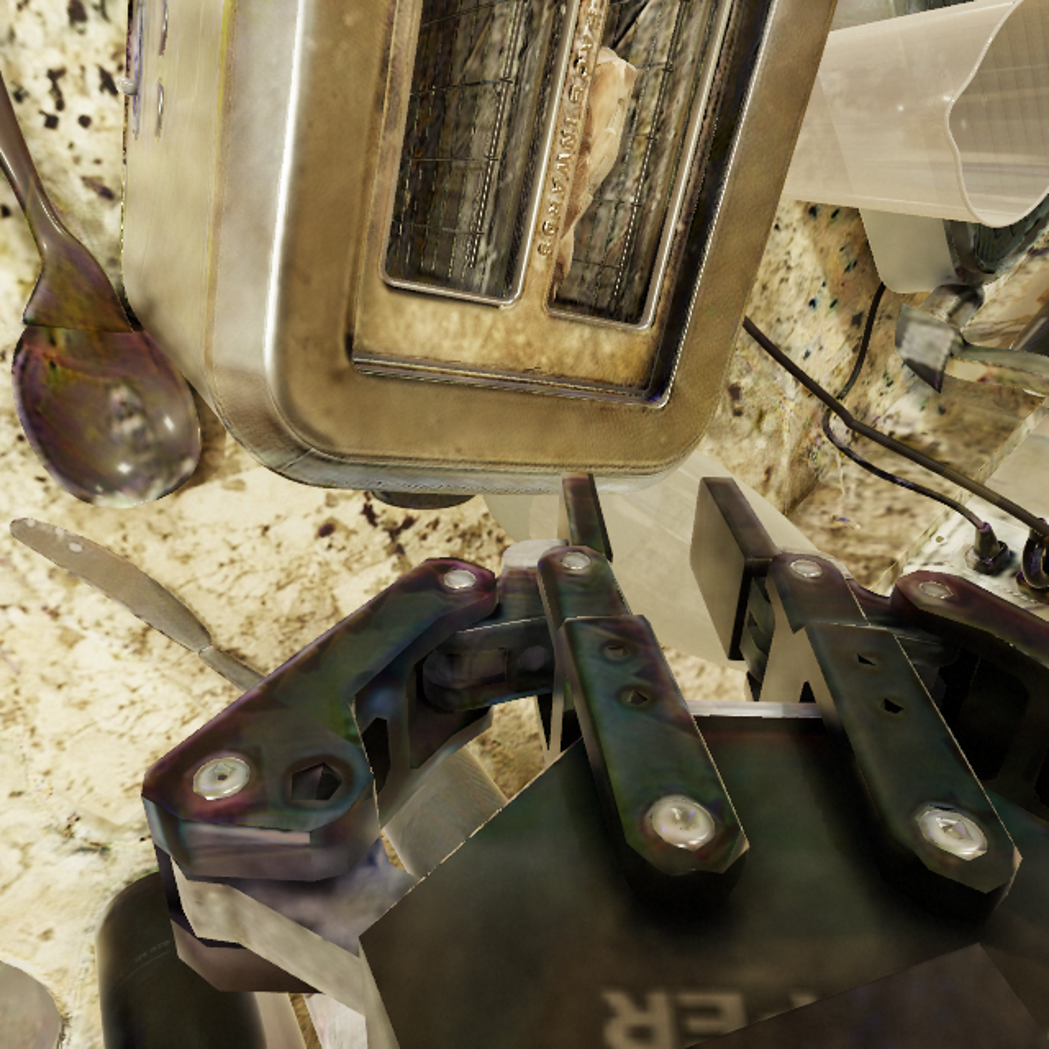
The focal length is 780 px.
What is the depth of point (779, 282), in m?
0.550
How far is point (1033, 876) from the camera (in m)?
0.077
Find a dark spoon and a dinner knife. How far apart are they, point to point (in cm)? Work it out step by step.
Dark spoon: pixel (123, 417), depth ≈ 35.8 cm
Dinner knife: pixel (58, 549), depth ≈ 36.9 cm
Difference across the image ≈ 7.1 cm
Depth difference = 36.9 - 35.8 = 1.1 cm
Straight-line distance = √(difference across the image² + depth difference²) = √(7.1² + 1.1²) = 7.2 cm
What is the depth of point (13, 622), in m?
0.372
